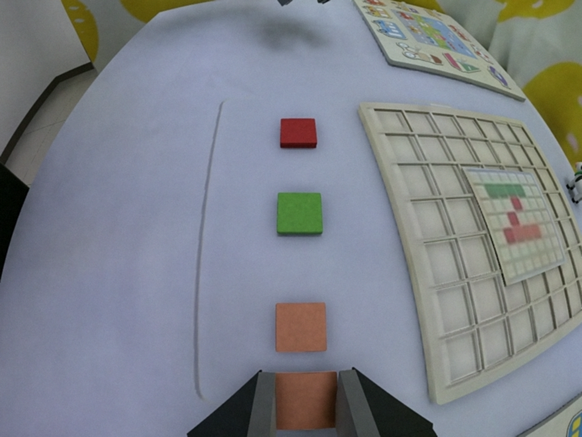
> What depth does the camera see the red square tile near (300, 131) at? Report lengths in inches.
about 7.0 in
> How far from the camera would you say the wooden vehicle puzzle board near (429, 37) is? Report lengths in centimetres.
about 27.6 cm
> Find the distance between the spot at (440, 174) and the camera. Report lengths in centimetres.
about 16.3 cm
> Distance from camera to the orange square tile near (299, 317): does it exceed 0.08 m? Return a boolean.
true
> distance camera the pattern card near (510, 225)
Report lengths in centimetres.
about 14.0 cm
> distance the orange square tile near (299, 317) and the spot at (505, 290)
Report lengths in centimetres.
about 13.7 cm
